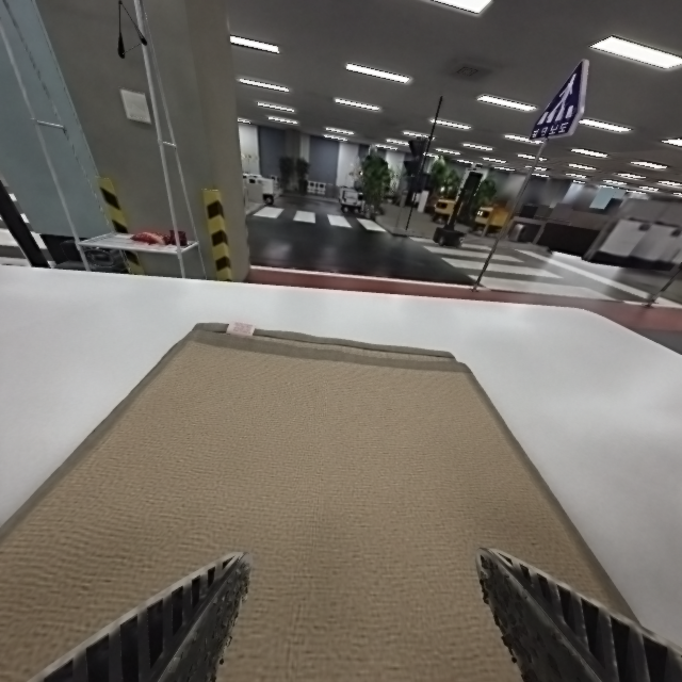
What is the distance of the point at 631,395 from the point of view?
295 mm

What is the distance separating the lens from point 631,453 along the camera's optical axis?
0.727 ft

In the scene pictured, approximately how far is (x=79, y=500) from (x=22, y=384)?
14.8cm

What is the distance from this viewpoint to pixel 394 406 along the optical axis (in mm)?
218

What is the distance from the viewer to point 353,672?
9.8 centimetres

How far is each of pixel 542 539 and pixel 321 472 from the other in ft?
0.465

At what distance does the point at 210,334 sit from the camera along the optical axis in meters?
0.259

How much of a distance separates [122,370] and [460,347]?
393 millimetres

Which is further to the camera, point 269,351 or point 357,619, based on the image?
point 269,351

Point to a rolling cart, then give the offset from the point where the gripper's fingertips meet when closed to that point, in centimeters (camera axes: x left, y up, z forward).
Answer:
(146,246), offset (122.2, 64.7, 141.1)

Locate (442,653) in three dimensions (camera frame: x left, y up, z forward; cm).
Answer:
(-4.5, -13.9, 10.5)

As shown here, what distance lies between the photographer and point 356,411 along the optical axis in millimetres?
210

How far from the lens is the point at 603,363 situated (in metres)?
0.351

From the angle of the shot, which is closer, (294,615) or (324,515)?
(294,615)

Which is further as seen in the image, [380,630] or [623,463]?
[623,463]

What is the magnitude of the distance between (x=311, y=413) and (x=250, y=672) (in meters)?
0.128

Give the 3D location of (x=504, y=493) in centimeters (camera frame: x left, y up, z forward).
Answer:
(-11.5, -10.7, 16.6)

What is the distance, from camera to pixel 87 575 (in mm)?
109
